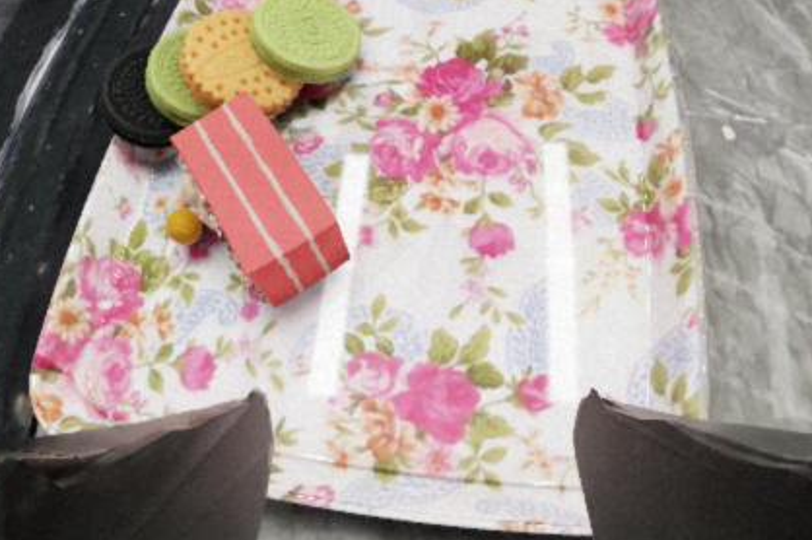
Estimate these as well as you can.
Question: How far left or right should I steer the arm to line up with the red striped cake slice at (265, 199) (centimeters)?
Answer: Estimate: 4.8 centimeters to the left.

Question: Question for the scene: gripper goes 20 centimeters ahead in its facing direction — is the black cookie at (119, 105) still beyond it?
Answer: no

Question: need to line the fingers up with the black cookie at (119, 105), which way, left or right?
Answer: Left.

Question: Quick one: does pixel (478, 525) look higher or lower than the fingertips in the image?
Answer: In the image, pixel (478, 525) appears lower than the fingertips.

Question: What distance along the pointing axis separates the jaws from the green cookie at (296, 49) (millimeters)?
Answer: 149 millimeters forward.

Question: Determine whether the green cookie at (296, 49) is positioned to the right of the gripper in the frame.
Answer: no

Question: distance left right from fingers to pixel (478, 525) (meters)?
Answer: Roughly 0.015 meters to the right for pixel (478, 525).

